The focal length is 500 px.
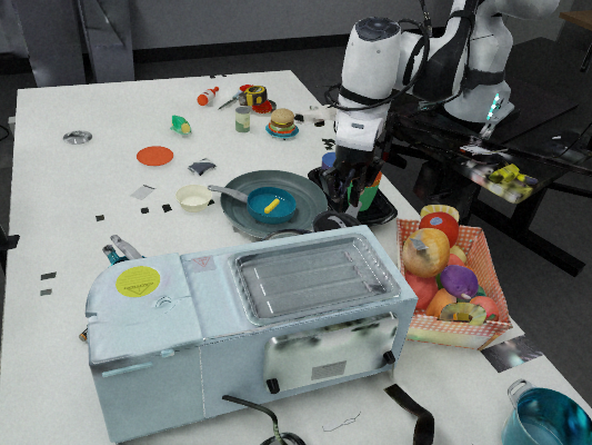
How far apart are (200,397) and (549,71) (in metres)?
1.783

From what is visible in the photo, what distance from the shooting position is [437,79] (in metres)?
0.809

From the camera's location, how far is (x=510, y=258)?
2.322 meters

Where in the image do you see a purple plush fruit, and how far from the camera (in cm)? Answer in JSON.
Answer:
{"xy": [457, 286], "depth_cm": 88.4}

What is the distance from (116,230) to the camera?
1.092m

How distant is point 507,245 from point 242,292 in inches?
78.96

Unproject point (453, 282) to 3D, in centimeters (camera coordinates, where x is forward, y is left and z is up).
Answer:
(88.9, -27.9, -10.5)

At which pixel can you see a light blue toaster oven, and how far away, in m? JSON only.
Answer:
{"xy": [181, 372], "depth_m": 0.657}

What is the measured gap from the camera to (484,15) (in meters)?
1.281

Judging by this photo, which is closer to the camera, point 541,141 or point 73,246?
point 73,246

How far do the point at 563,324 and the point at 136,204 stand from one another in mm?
1752

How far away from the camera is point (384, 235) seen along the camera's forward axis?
1.161 metres

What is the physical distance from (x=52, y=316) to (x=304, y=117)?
0.574 m

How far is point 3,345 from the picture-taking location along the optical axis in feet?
2.772

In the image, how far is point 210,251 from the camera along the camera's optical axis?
2.541ft

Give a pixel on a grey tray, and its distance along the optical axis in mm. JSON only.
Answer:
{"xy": [303, 288], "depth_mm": 738}

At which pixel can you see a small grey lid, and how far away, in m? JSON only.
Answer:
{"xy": [80, 137], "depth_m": 1.353}

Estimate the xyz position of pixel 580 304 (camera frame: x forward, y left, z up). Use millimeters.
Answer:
(2131, -1205, -346)

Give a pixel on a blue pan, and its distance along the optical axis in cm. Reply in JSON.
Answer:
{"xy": [284, 205], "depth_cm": 119.9}

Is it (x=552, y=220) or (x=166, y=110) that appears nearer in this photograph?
(x=166, y=110)

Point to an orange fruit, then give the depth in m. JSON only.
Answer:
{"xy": [425, 243], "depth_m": 0.891}

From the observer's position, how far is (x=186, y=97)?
5.300 feet

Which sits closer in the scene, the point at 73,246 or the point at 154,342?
the point at 154,342
